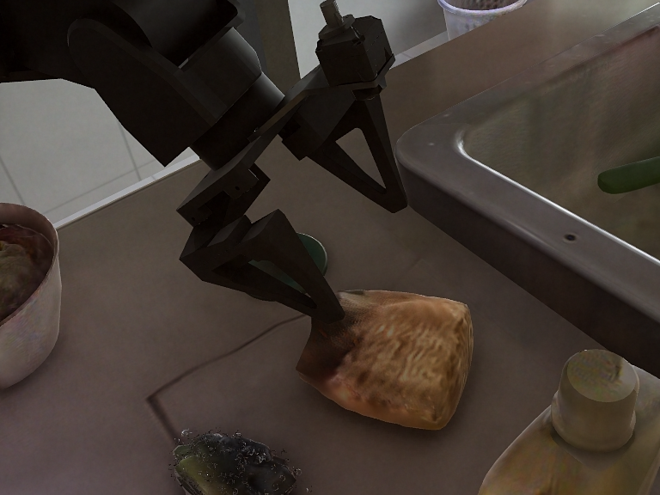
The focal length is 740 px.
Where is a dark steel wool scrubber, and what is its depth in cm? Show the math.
Pixel: (201, 469)
Opposite edges: (175, 462), (289, 462)
Size in the image = 289 - 175 = 114 px
Physical size ≈ 6.3 cm
Distance = focal length · physical size / size in the image = 740 · 6.3 / 114 = 40.9 cm
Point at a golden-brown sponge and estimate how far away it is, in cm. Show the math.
Pixel: (404, 360)
Opposite edges: (310, 333), (468, 373)
Size in the image = √((468 - 310)² + (373 - 333)²) = 163 px
Physical size ≈ 9.6 cm
Distance = focal length · physical size / size in the image = 740 · 9.6 / 163 = 43.6 cm
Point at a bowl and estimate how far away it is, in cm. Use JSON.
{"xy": [27, 328], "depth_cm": 46.8}
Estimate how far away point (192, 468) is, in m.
0.40
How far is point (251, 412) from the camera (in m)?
0.47
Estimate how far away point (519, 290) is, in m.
0.52
